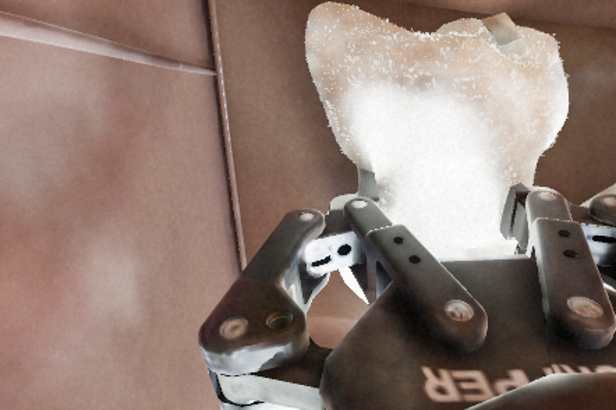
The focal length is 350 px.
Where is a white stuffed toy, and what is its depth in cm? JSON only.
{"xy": [495, 101], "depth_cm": 11.5}
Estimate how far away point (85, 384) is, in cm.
8.4
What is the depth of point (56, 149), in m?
0.078
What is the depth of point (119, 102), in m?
0.102
